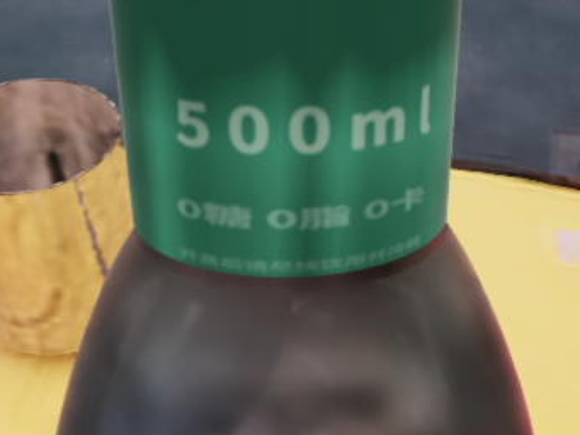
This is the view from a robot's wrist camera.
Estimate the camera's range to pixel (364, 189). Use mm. 86 millimetres
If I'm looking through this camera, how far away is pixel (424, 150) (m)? 0.090 metres
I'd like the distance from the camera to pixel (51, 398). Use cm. 30.5 centimetres
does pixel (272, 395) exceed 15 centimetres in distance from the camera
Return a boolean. False
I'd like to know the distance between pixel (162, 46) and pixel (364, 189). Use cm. 2.4 centimetres
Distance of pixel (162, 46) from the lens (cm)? 8.4 centimetres
